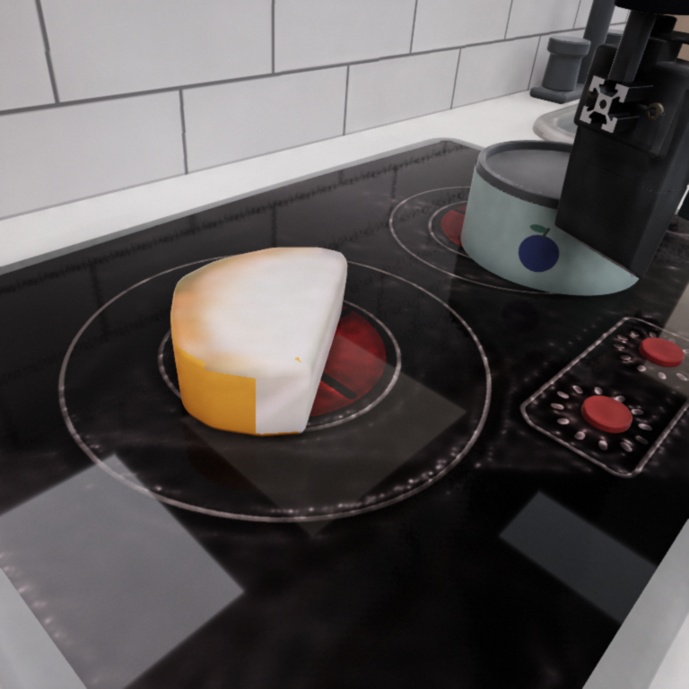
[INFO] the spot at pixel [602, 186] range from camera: 0.151 meters
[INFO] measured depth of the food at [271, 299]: 0.141 meters
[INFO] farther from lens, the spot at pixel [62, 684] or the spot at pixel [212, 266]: the spot at pixel [212, 266]
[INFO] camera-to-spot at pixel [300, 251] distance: 0.161 meters
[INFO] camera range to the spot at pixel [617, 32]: 0.456 meters
